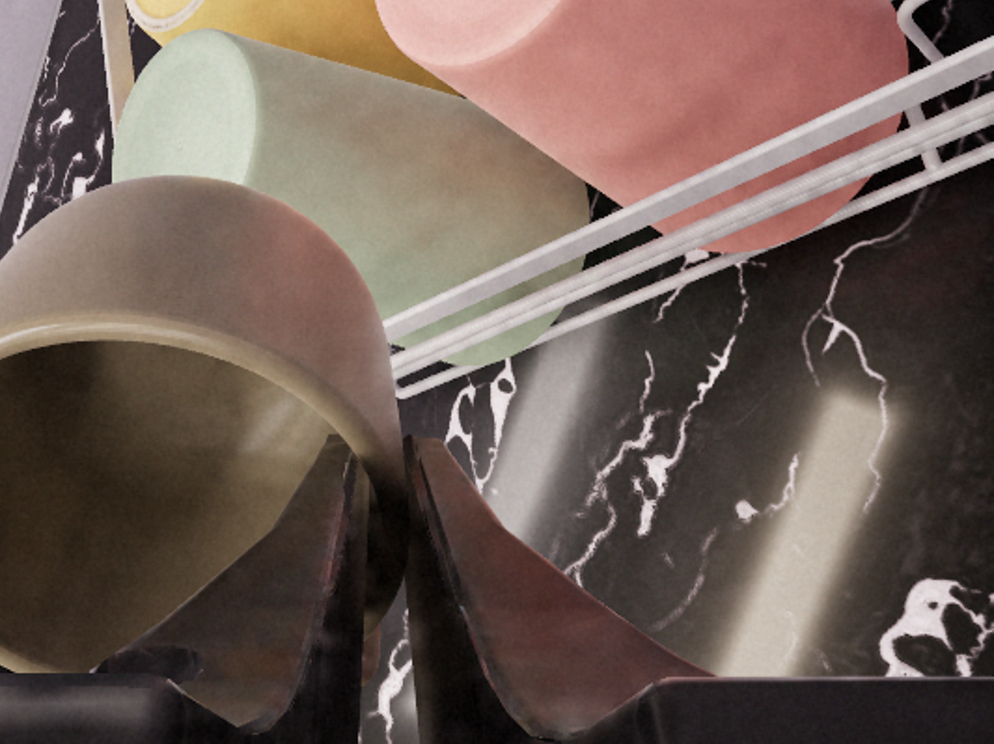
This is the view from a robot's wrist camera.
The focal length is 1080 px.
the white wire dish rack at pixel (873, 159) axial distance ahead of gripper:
3.7 in
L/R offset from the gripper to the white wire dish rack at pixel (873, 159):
4.1 in to the right
